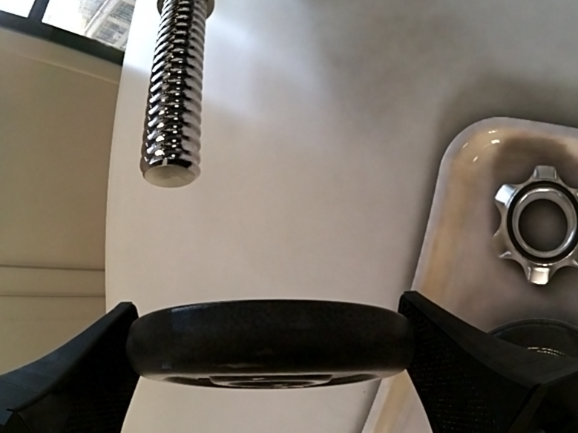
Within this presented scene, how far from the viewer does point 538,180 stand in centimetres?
12.6

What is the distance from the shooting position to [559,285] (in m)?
0.127

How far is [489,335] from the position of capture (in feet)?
0.272

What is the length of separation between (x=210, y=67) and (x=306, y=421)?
31.6 cm

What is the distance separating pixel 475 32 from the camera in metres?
0.166

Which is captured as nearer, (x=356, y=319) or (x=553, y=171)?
(x=356, y=319)

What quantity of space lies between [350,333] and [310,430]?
173 mm

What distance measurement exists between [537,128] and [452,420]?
132mm

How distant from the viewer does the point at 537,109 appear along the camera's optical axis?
14.4cm

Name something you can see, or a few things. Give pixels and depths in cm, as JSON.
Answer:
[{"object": "black plate", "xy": [369, 336], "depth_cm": 7.5}, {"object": "silver dumbbell bar", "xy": [183, 4], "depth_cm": 15.1}, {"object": "silver nut", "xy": [524, 192], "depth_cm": 12.9}]

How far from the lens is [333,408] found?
0.195m

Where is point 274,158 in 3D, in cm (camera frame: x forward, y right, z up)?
(25.0, -1.0, 4.2)

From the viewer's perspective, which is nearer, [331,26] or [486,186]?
[486,186]

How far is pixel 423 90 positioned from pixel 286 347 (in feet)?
0.565

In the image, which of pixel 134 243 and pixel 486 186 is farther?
pixel 134 243

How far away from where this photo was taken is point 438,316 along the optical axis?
0.319ft

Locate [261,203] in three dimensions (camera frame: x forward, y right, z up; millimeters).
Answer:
(253, -20, 9)

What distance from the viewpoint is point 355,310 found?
0.254ft
